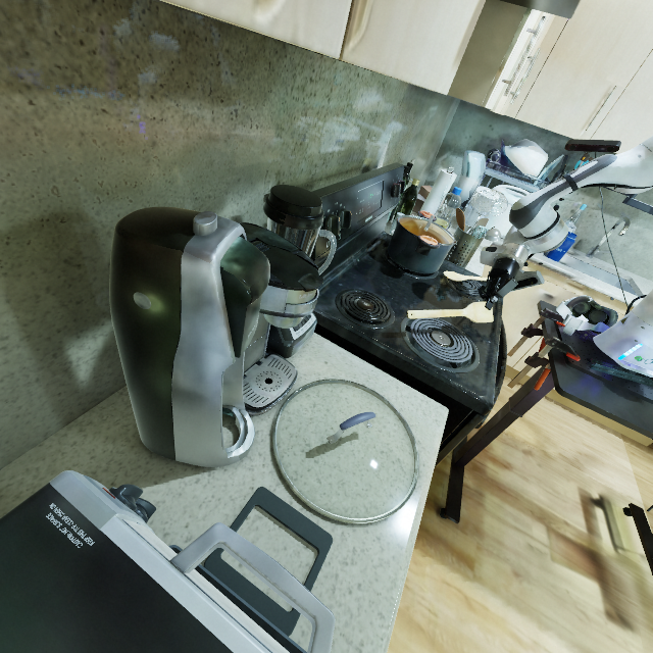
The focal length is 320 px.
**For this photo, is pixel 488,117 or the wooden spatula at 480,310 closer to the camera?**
the wooden spatula at 480,310

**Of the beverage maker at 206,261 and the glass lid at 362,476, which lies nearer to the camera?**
the beverage maker

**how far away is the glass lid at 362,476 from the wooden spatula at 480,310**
about 613 millimetres

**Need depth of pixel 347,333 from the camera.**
about 868 millimetres

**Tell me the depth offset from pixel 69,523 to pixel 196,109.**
about 185 millimetres

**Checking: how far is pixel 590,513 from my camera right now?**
about 1709 millimetres

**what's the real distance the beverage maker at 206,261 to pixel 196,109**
about 315 millimetres

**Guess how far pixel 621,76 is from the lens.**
about 1599 millimetres

